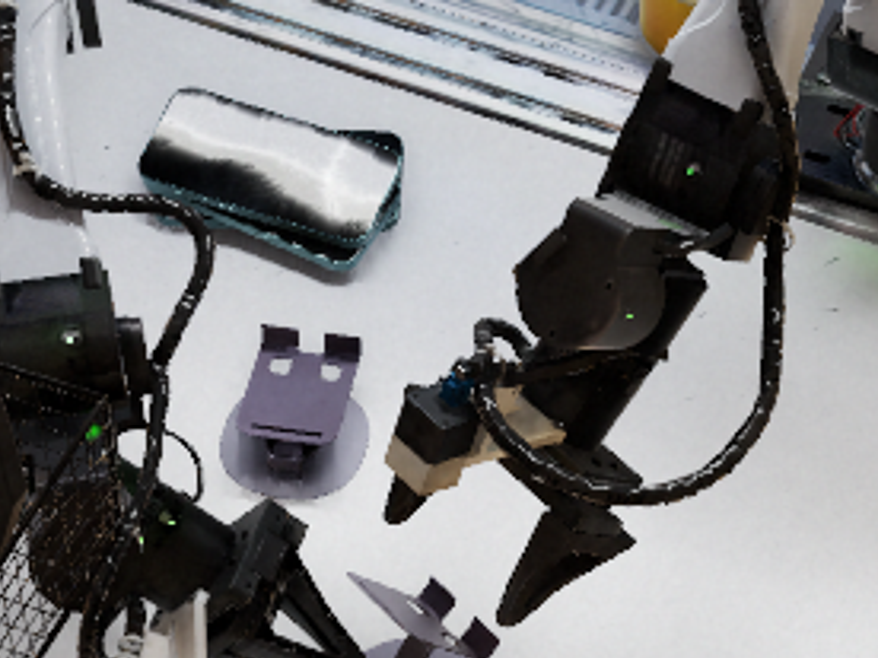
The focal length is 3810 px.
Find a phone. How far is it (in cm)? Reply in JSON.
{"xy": [246, 144], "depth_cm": 225.8}
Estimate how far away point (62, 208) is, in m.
1.967
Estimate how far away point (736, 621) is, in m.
2.112
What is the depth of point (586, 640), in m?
2.101
